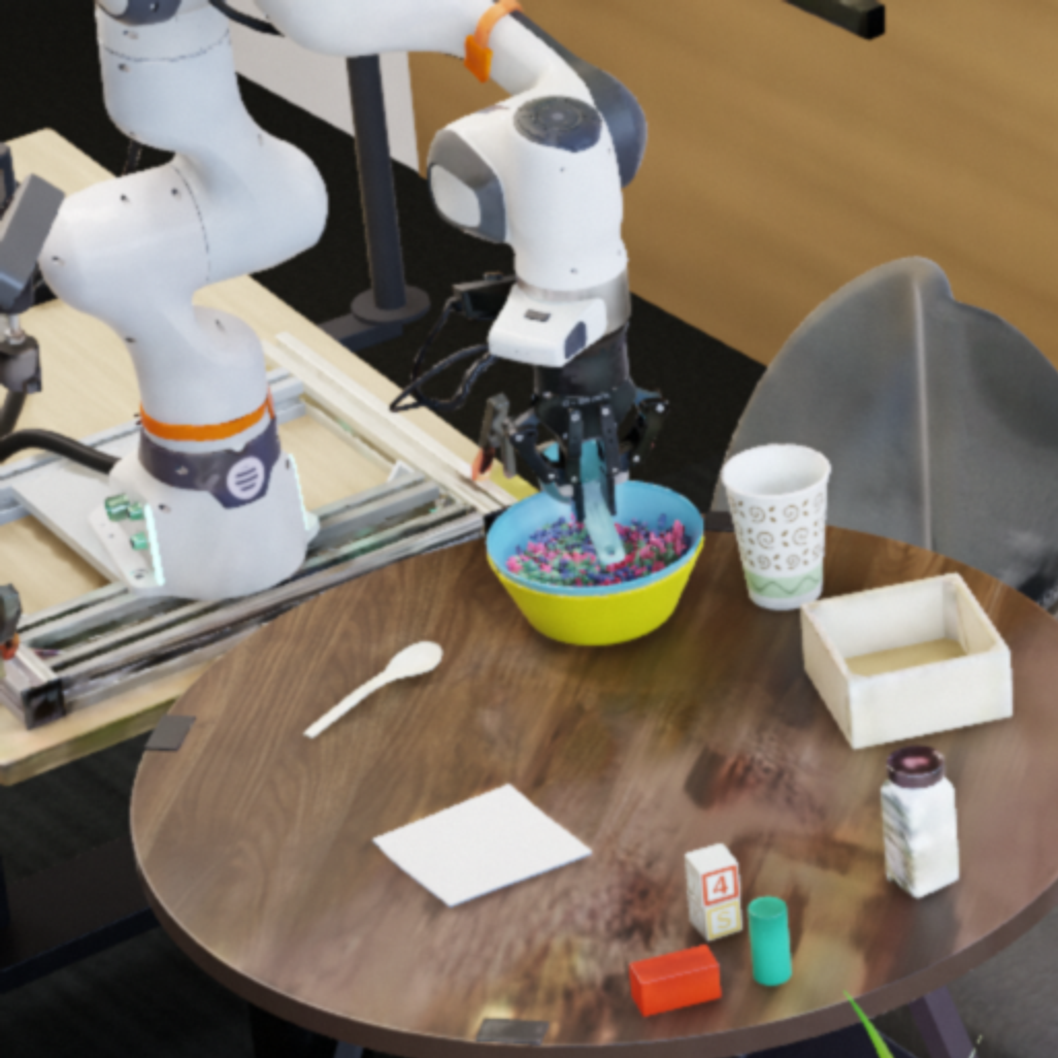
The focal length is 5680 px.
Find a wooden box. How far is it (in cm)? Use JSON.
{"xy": [920, 632], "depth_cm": 451.6}
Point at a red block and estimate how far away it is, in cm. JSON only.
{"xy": [702, 982], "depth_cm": 410.1}
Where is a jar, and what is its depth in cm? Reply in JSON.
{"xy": [922, 856], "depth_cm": 419.9}
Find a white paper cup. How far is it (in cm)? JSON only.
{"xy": [774, 504], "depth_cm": 452.2}
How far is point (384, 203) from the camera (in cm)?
545.4
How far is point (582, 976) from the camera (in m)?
4.146
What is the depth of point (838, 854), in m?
4.272
